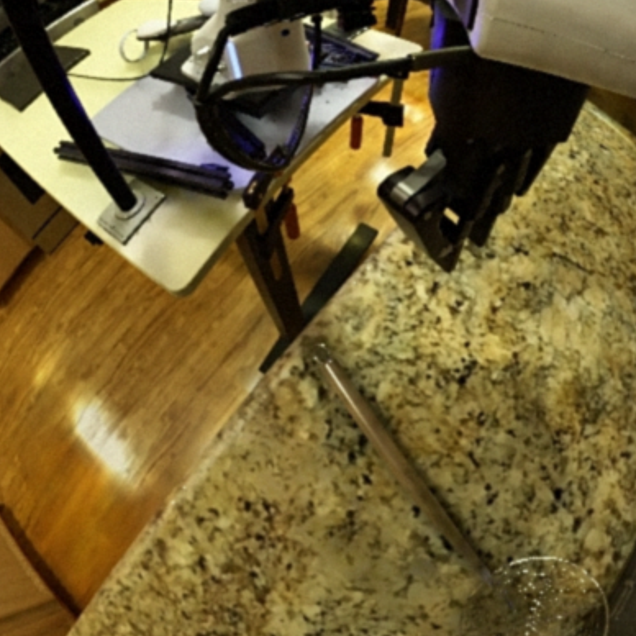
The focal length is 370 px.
Question: If I'm looking through this camera, how far away is point (102, 153)? Round it.
Answer: roughly 14 inches

Question: How far is point (405, 161) from where the picture was taken? Round it.
Answer: roughly 61 inches

Question: Who is nearer to the camera, point (230, 168) or point (282, 422)?
Answer: point (282, 422)

Question: Say the depth of the wire skimmer strainer near (392, 453). Round it.
Answer: roughly 11 inches

Question: From the camera, how far is point (302, 451)? Round it.
Answer: roughly 12 inches

